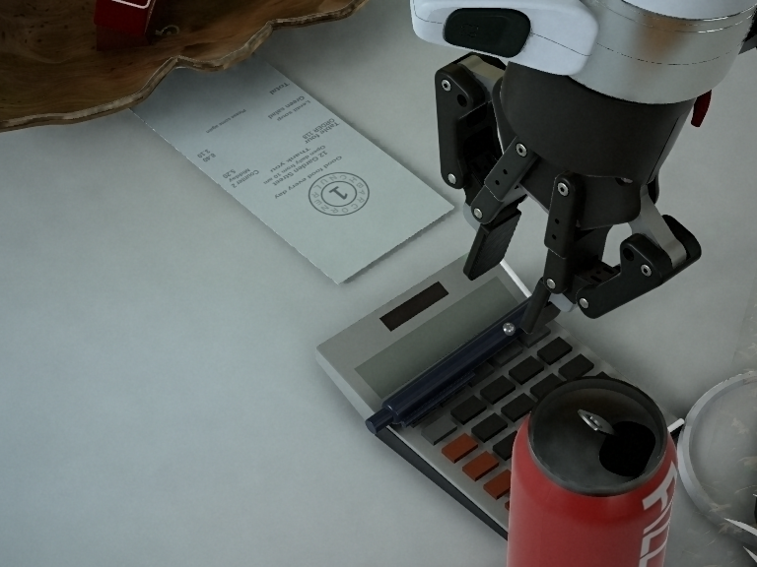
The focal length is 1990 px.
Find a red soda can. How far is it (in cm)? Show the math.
Pixel: (616, 501)
Endpoints: (511, 469), (677, 477)
Span in the image = √((677 - 511)² + (477 - 469)²) = 166 px
True span ≈ 6.5 cm
Distance from the camera = focal length × true span / span in the image = 1990 × 6.5 / 166 = 77.9 cm
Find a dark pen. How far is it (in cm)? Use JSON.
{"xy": [403, 409], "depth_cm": 91.1}
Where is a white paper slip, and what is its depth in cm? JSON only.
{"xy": [301, 177], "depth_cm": 104.7}
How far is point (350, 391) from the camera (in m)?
0.929
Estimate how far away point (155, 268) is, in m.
1.010
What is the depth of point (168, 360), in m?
0.968
